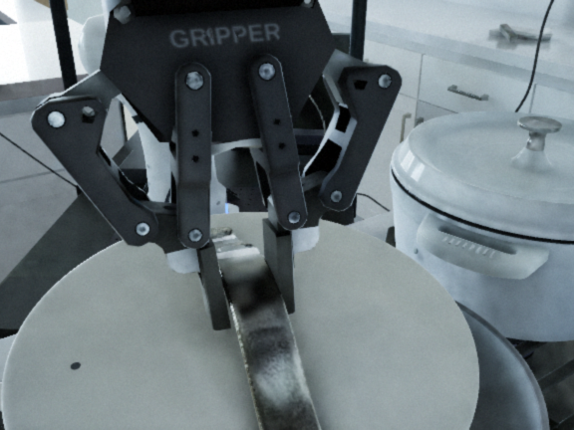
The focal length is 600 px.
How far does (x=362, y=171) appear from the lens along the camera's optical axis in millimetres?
235

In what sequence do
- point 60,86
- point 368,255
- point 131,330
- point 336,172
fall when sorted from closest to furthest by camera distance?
point 336,172, point 131,330, point 368,255, point 60,86

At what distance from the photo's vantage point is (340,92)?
23.3 cm

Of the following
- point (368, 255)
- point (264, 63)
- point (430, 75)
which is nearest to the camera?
point (264, 63)

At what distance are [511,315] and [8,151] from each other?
1318 millimetres

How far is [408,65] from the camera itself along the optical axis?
2108 millimetres

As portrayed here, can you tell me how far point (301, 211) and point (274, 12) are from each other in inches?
2.93

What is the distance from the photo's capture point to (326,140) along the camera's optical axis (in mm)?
251

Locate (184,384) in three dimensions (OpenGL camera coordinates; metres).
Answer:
(-0.040, -0.067, -0.237)

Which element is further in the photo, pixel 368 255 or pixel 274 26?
pixel 368 255

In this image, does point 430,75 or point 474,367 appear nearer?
point 474,367

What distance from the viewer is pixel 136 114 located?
35.02 inches

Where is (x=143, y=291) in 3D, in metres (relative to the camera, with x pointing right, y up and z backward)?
(-0.068, -0.036, -0.286)

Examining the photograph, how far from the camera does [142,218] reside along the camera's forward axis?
216mm

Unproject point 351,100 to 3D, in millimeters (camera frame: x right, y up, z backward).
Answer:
(24, 44, -225)

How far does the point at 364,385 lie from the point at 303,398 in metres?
0.031

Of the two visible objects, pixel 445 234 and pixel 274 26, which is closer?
pixel 274 26

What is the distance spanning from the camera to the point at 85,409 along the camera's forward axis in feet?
0.745

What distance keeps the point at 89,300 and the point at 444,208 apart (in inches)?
10.88

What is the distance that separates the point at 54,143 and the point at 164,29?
53 millimetres

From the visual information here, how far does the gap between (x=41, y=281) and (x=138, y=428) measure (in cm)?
87.5

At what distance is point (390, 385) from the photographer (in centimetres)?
23.8

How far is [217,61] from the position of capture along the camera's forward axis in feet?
0.689
